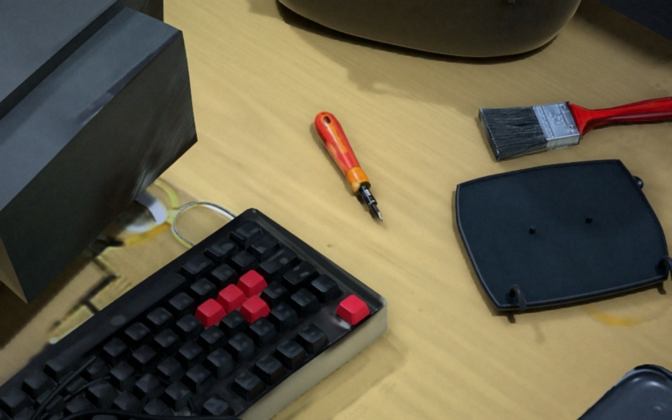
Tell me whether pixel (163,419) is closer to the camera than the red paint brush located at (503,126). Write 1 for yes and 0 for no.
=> 1
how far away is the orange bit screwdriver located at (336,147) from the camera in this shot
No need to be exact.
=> 4ft
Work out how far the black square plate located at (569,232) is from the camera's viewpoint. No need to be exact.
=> 4ft
